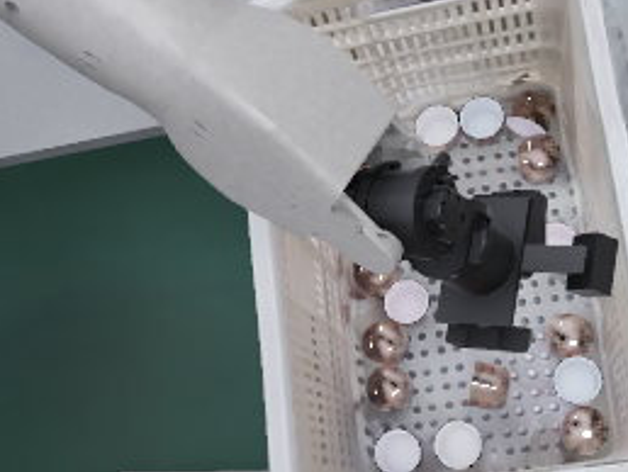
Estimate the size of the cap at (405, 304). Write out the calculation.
Actual size ≈ 5.7 cm
Edges: (384, 304), (430, 304)
Apparent size = 430 - 384 = 46 px
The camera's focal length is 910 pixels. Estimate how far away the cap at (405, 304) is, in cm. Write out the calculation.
Distance = focal length × actual size / apparent size = 910 × 5.7 / 46 = 112.8 cm
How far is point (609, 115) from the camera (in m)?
0.819
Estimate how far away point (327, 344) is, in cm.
98.5
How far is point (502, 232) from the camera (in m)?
0.687
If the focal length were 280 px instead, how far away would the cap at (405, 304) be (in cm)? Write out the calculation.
Distance = focal length × actual size / apparent size = 280 × 5.7 / 46 = 34.7 cm
